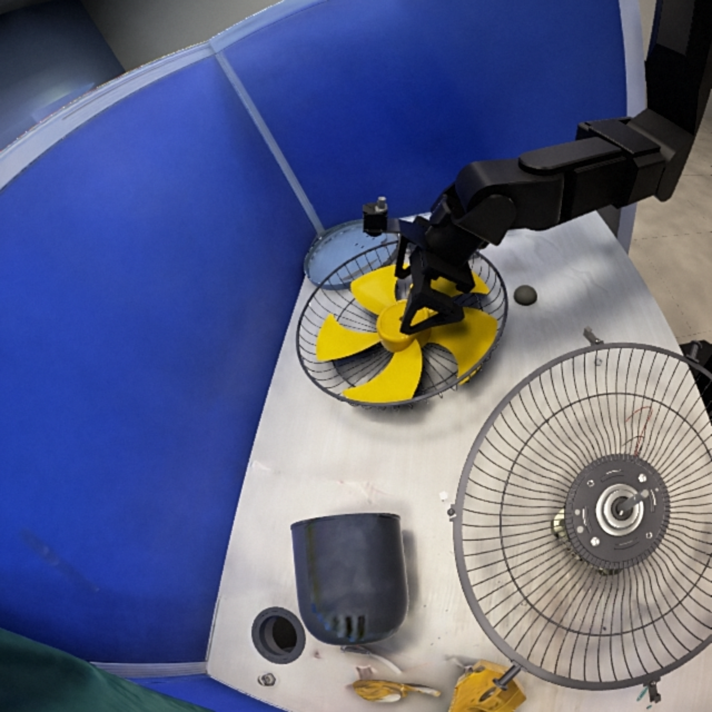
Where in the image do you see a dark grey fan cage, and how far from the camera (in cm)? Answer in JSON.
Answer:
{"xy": [605, 501], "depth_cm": 23.3}

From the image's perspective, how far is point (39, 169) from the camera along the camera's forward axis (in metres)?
0.209

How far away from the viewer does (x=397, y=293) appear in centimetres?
58.2

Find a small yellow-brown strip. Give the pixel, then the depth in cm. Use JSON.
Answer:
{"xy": [397, 692], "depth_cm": 24.4}

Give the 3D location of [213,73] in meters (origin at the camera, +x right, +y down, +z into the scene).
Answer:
(-0.238, -0.469, 0.431)

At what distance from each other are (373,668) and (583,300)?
0.543 metres

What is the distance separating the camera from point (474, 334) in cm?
43.4

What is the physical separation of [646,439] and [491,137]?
0.548 metres

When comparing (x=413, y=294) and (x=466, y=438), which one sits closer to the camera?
(x=413, y=294)

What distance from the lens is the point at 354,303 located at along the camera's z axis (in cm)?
60.5

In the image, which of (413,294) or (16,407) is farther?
(413,294)

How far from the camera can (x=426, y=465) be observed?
15.78 inches

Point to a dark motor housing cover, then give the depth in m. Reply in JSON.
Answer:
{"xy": [336, 594], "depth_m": 0.251}

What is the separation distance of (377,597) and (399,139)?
67.5cm

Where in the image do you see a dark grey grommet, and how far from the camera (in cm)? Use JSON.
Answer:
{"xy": [267, 649], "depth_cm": 32.3}

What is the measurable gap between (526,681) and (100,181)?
2.206 ft

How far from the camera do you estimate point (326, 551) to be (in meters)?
0.275

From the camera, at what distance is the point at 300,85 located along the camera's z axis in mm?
487

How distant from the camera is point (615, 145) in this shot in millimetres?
289

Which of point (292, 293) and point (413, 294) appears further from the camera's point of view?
point (292, 293)

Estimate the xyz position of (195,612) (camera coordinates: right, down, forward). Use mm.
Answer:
(-203, 323, 337)
